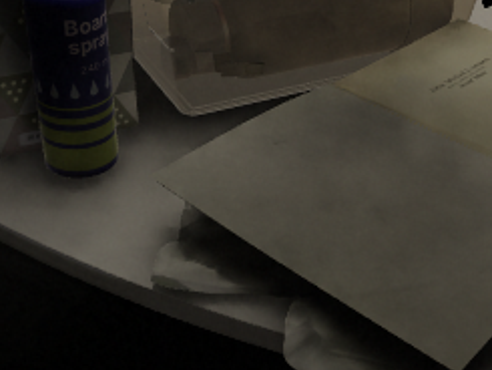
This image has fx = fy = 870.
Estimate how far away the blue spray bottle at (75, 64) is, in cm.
55.8
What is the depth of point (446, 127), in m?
0.639
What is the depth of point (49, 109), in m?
0.592
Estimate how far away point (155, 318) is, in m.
1.527
